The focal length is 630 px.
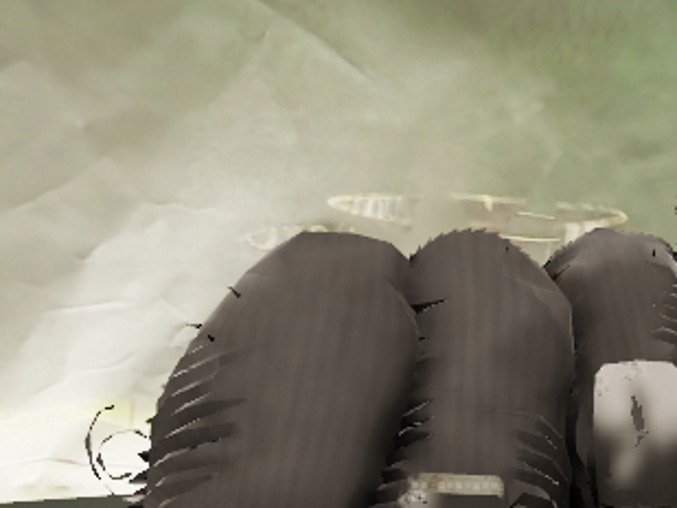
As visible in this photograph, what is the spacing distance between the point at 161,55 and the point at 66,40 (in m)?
0.09

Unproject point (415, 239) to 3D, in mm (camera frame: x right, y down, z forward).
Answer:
(115, -21, 920)

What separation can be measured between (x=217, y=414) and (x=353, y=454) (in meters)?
0.01

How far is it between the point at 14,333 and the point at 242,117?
0.47m

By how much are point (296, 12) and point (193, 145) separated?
0.21 meters

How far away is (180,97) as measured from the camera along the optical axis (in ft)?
2.57

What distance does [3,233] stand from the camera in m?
0.93

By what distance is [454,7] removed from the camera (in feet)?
2.34

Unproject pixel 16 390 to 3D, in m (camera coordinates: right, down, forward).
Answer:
(-0.423, 0.187, 1.105)

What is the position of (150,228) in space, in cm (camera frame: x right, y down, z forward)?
(-21.7, -3.6, 91.1)

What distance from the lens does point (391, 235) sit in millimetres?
914

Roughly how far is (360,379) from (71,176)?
0.87 meters

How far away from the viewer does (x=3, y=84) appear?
31.26 inches

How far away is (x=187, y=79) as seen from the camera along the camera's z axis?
0.77 metres

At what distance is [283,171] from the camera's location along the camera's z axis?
2.770ft

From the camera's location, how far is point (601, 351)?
0.06 meters

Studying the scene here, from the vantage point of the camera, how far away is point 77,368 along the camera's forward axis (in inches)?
42.47
